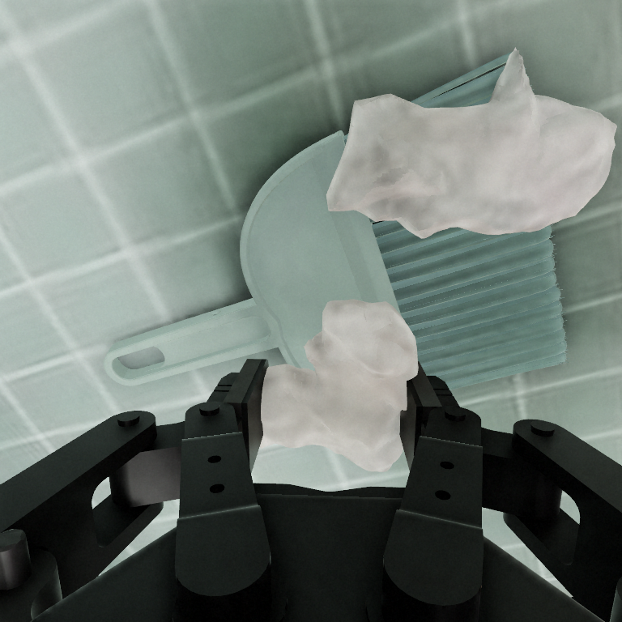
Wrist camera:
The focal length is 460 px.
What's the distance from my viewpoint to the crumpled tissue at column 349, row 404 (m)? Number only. 0.141
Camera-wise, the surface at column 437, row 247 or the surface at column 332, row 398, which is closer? surface at column 332, row 398
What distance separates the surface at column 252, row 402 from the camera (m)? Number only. 0.129
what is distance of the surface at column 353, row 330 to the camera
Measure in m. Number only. 0.133
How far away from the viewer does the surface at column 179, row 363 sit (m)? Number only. 0.207
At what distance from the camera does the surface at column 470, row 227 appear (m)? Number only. 0.143
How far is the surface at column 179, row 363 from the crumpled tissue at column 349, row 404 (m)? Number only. 0.097
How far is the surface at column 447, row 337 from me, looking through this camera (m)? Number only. 0.192
